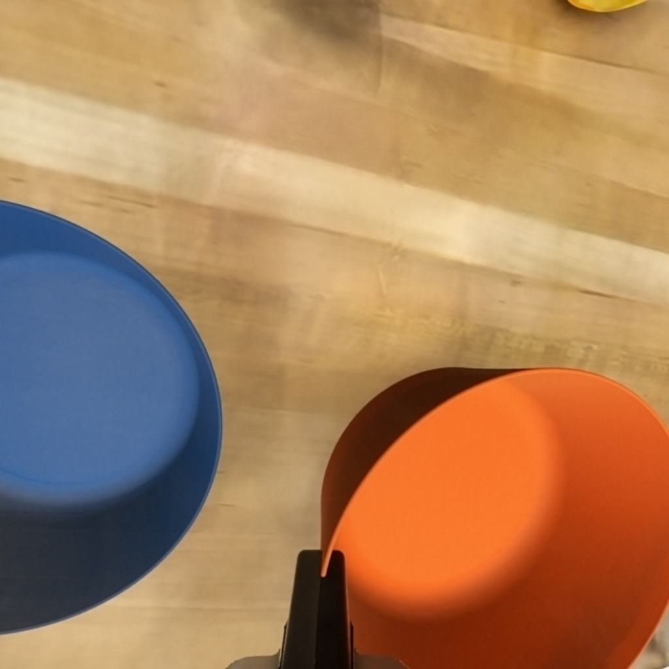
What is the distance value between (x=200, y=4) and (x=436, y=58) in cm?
9.2

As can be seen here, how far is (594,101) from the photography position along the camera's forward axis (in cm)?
17.4

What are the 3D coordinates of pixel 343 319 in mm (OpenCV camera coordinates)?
(4, -6, 165)

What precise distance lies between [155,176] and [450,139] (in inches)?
4.75

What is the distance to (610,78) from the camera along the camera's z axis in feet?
0.57

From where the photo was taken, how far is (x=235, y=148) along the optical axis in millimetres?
146

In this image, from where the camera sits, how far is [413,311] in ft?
0.56

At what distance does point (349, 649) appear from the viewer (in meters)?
0.08

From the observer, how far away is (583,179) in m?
0.18

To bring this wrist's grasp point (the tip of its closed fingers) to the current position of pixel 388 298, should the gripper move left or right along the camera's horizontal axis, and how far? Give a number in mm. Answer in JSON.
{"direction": "right", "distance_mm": 27}

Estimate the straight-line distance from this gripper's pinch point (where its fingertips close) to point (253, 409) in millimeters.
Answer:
76

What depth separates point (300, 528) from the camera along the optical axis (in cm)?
17.6

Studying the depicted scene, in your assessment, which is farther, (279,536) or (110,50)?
(279,536)

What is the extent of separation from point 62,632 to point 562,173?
11.75 inches

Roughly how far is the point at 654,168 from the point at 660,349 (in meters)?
0.09

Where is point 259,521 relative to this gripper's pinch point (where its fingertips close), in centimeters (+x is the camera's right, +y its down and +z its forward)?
(-3.0, 1.6, 6.8)

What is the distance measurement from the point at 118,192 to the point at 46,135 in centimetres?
2.8

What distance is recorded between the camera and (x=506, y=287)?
179 millimetres

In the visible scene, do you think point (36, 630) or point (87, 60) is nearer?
point (87, 60)

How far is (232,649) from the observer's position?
0.18m

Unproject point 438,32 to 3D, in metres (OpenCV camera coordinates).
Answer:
(0.042, -0.123, 0.155)

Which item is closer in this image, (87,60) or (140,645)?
(87,60)

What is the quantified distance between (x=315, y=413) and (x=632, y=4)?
20.6 cm

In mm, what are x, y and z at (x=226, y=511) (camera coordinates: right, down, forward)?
(-48, 78, 168)

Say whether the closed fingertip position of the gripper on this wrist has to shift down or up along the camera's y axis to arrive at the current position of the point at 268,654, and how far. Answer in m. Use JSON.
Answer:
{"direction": "down", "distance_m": 0.086}
